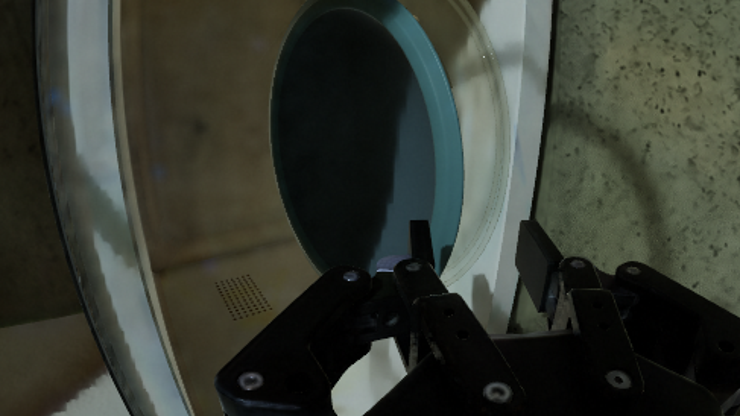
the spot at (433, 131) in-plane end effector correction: 0.6 in left; 1.5 in up
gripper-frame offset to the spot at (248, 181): 7.7 in left; 2.4 in down; 10.2 in forward
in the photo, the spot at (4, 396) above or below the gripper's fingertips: below
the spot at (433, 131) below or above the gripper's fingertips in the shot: above
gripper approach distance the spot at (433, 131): 1.5 in
